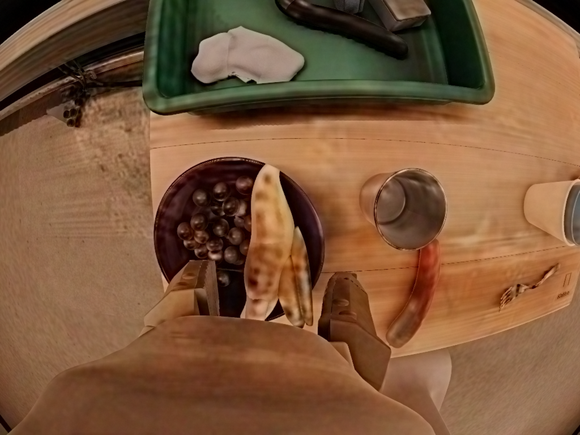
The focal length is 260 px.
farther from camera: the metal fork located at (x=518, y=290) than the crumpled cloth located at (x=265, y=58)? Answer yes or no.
yes
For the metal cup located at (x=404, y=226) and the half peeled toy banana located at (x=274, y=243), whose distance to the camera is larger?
The metal cup sits farther back.
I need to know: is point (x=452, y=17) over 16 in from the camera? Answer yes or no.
no
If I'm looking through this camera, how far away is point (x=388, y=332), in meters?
Maybe 0.302 m.
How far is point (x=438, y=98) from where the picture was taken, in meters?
Point (x=438, y=98) sits about 0.193 m away.
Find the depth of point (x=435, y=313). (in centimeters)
The camera is 31.4 cm from point (x=435, y=313).
